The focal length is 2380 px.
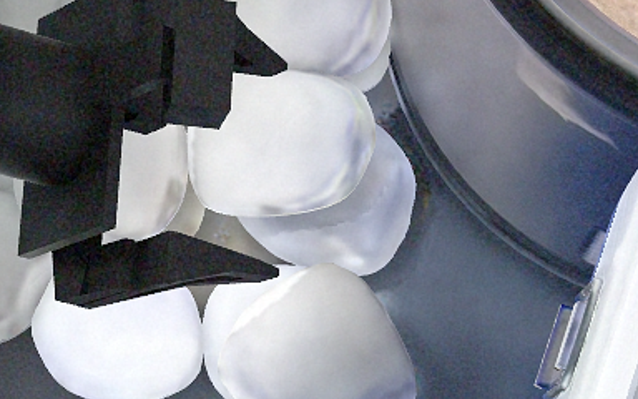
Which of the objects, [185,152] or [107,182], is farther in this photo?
[185,152]

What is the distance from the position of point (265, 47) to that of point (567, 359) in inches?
7.15

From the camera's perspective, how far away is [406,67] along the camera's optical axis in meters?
1.297

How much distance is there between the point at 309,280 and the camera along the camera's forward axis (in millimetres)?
1250

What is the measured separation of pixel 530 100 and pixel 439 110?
0.473ft

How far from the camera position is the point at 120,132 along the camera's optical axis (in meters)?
0.922

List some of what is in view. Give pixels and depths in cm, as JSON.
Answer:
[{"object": "wrapped rice packet", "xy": [313, 368], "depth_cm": 122.7}, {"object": "large round rice container", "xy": [627, 60], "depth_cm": 102.5}]

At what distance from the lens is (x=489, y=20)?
1.096 meters

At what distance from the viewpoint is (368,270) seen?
130.2 centimetres

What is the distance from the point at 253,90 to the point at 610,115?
0.863ft

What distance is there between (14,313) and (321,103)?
0.200 m

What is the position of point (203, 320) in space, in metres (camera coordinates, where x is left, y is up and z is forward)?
(0.063, -0.065, 1.292)

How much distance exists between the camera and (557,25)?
3.401 ft

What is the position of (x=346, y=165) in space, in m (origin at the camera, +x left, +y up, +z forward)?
(-0.015, 0.018, 1.263)

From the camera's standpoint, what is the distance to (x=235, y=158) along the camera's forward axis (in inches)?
49.62

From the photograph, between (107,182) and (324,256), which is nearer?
(107,182)

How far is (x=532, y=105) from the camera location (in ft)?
3.695
